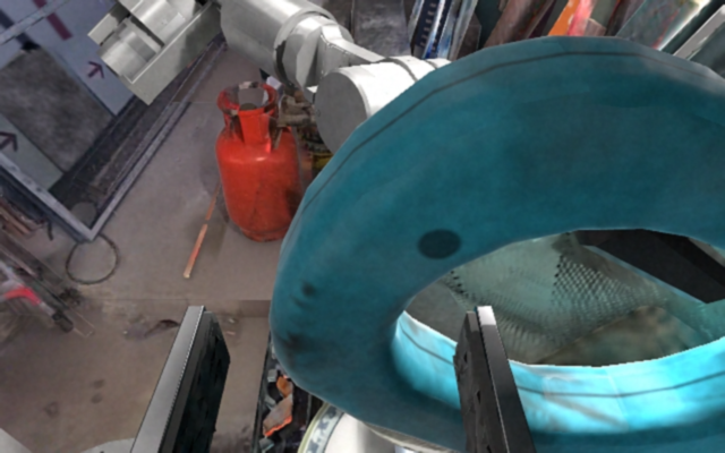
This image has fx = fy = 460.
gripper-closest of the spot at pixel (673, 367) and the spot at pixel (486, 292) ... spot at pixel (486, 292)
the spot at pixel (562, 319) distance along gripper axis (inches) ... 2.4
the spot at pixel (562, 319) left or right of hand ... right
